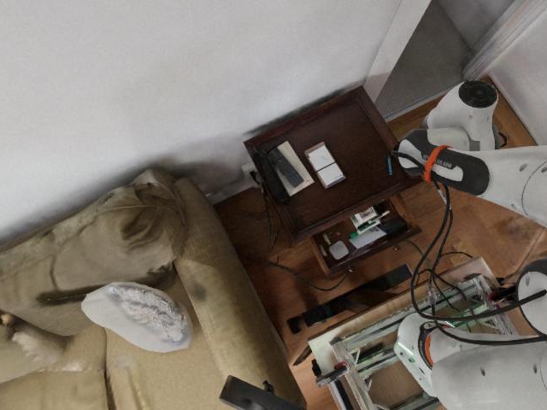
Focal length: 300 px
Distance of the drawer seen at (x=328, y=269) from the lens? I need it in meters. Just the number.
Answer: 1.10
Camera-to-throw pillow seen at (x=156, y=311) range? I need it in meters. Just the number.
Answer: 0.91
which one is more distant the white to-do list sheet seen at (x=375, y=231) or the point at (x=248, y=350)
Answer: white to-do list sheet seen at (x=375, y=231)
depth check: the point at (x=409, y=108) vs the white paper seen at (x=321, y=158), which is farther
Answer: point at (x=409, y=108)
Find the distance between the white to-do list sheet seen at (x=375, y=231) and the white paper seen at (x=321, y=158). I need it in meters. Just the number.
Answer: 0.35
